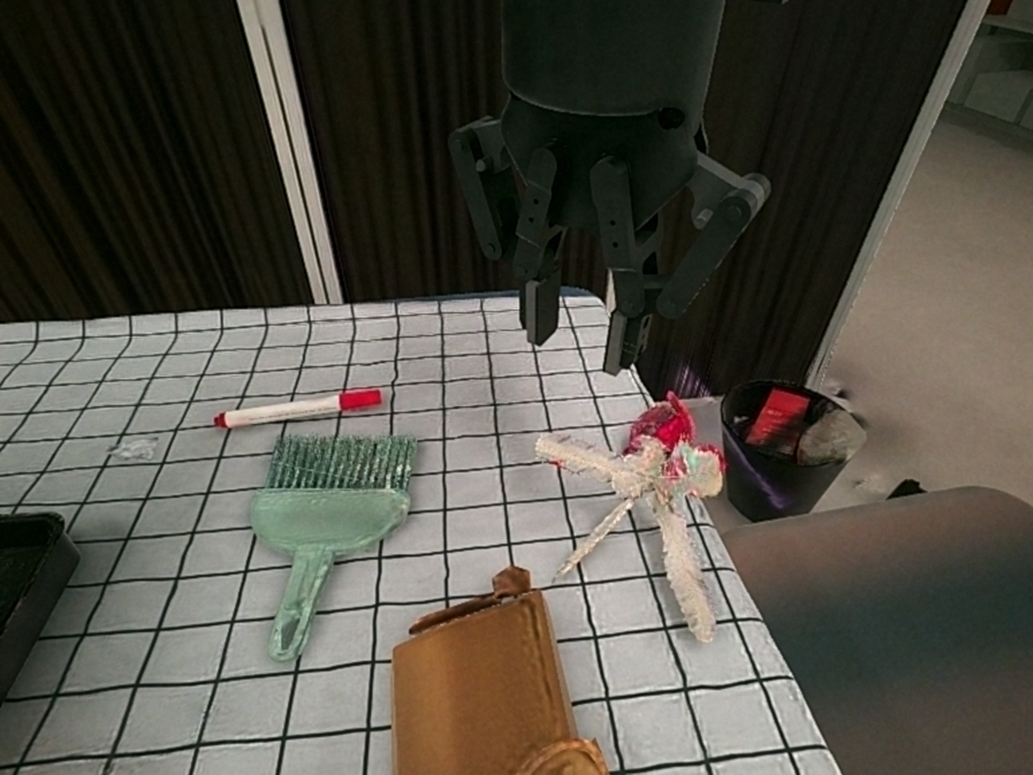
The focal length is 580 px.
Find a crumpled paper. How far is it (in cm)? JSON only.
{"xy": [834, 425], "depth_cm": 103.7}
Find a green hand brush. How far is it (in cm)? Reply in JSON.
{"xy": [336, 518], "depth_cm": 43.5}
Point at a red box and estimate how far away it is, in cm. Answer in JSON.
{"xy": [770, 431], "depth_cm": 104.6}
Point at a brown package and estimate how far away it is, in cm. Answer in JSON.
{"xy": [487, 713], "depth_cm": 29.5}
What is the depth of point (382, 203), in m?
0.870
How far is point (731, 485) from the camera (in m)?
1.246
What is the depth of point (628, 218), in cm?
22.5
